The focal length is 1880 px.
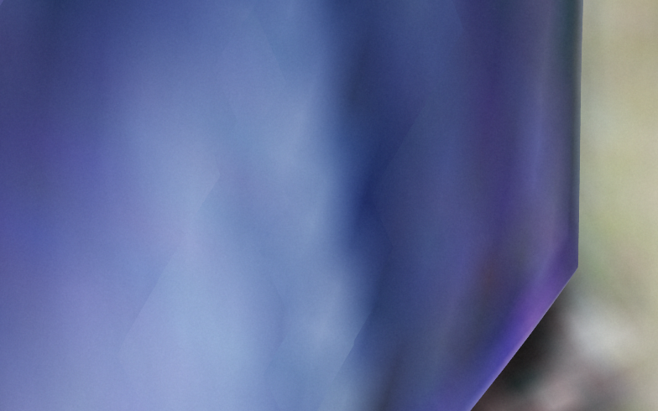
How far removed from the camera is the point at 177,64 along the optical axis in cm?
29.1

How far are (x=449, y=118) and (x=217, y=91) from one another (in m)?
0.06

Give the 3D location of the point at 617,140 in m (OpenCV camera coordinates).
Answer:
(0.066, -0.015, 0.429)

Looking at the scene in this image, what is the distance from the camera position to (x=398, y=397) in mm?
318

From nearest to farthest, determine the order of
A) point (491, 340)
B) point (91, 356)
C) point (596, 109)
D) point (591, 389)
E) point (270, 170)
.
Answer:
point (91, 356), point (270, 170), point (491, 340), point (591, 389), point (596, 109)

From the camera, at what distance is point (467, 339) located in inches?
13.16

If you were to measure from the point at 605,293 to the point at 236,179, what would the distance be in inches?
5.43

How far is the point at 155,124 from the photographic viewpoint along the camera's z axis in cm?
28.7

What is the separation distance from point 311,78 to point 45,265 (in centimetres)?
6.0

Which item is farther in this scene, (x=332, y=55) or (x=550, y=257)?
(x=550, y=257)

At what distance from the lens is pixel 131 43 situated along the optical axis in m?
0.29

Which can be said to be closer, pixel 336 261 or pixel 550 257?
pixel 336 261

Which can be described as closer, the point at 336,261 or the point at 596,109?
the point at 336,261

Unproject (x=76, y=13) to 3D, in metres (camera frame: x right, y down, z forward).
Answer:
(-0.037, -0.028, 0.280)

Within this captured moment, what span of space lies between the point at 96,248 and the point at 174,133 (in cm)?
2.3

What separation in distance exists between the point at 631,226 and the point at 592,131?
0.03 m

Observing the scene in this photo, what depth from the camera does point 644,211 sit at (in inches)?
16.60

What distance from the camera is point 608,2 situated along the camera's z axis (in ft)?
1.46

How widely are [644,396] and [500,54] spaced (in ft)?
0.29

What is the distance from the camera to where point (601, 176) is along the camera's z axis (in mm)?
426

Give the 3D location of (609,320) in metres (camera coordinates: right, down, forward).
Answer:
(0.061, 0.025, 0.406)

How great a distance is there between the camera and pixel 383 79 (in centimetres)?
32.4

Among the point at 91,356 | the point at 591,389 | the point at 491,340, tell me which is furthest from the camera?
the point at 591,389
